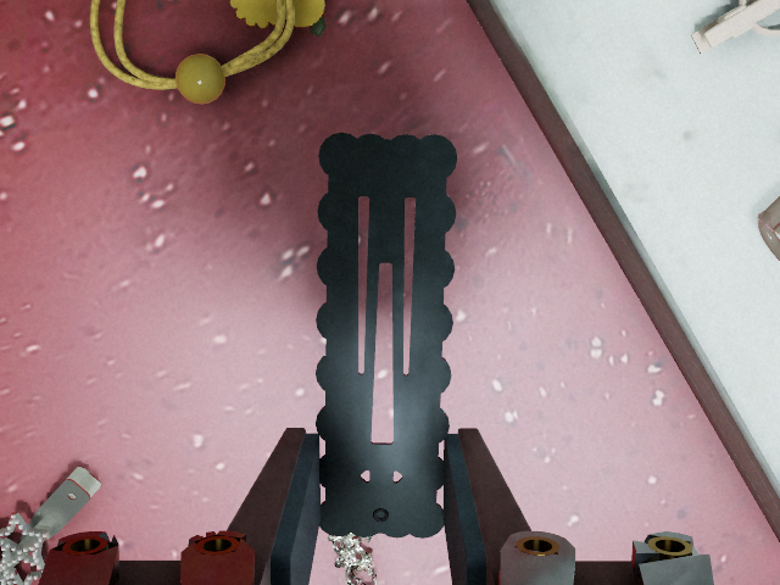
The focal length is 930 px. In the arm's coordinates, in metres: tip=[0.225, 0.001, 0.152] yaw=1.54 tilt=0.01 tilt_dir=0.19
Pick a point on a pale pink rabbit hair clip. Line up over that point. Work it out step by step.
Pale pink rabbit hair clip: at (759, 9)
Going straight down, the gripper lands at: (383, 376)
Offset right in the picture: about 0.101 m
Offset up in the picture: about 0.105 m
Picture right, in the arm's axes = (cos(yaw), sin(yaw)) = (cos(1.54), sin(1.54)) = (0.031, 1.000)
Picture up, in the arm's axes = (-sin(yaw), cos(yaw)) = (-1.000, 0.031)
Move = offset right * picture right + offset up * picture up = 0.101 * (0.031, 1.000) + 0.105 * (-1.000, 0.031) = (-0.102, 0.104) m
Goal = tip + move = (0.225, 0.001) + (-0.102, 0.104) = (0.123, 0.105) m
Distance to move = sqrt((-0.102)^2 + 0.104^2) = 0.146 m
Lined up before moving (within 0.02 m)? 0.146 >= 0.02, so no
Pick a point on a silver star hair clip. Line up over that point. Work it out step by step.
Silver star hair clip: at (66, 494)
Going straight down, the gripper lands at: (383, 376)
Offset right in the picture: about -0.094 m
Offset up in the picture: about -0.034 m
Picture right, in the arm's axes = (cos(yaw), sin(yaw)) = (cos(1.54), sin(1.54)) = (0.031, 1.000)
Picture up, in the arm's axes = (-sin(yaw), cos(yaw)) = (-1.000, 0.031)
Move = offset right * picture right + offset up * picture up = -0.094 * (0.031, 1.000) + (-0.034) * (-1.000, 0.031) = (0.031, -0.095) m
Goal = tip + move = (0.225, 0.001) + (0.031, -0.095) = (0.256, -0.094) m
Distance to move = sqrt(0.031^2 + (-0.095)^2) = 0.100 m
Lined up before moving (within 0.02 m)? 0.100 >= 0.02, so no
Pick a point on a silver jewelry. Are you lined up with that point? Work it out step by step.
Silver jewelry: at (350, 540)
Going straight down, the gripper lands at: (383, 376)
Offset right in the picture: about -0.010 m
Offset up in the picture: about -0.051 m
Picture right, in the arm's axes = (cos(yaw), sin(yaw)) = (cos(1.54), sin(1.54)) = (0.031, 1.000)
Picture up, in the arm's axes = (-sin(yaw), cos(yaw)) = (-1.000, 0.031)
Move = offset right * picture right + offset up * picture up = -0.010 * (0.031, 1.000) + (-0.051) * (-1.000, 0.031) = (0.051, -0.012) m
Goal = tip + move = (0.225, 0.001) + (0.051, -0.012) = (0.276, -0.011) m
Distance to move = sqrt(0.051^2 + (-0.012)^2) = 0.052 m
Lined up (within 0.02 m)? 0.052 >= 0.02, so no
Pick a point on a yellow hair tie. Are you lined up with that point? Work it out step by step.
Yellow hair tie: at (196, 76)
Going straight down, the gripper lands at: (383, 376)
Offset right in the picture: about -0.051 m
Offset up in the picture: about 0.086 m
Picture right, in the arm's axes = (cos(yaw), sin(yaw)) = (cos(1.54), sin(1.54)) = (0.031, 1.000)
Picture up, in the arm's axes = (-sin(yaw), cos(yaw)) = (-1.000, 0.031)
Move = offset right * picture right + offset up * picture up = -0.051 * (0.031, 1.000) + 0.086 * (-1.000, 0.031) = (-0.088, -0.048) m
Goal = tip + move = (0.225, 0.001) + (-0.088, -0.048) = (0.137, -0.047) m
Distance to move = sqrt((-0.088)^2 + (-0.048)^2) = 0.100 m
Lined up (within 0.02 m)? 0.100 >= 0.02, so no
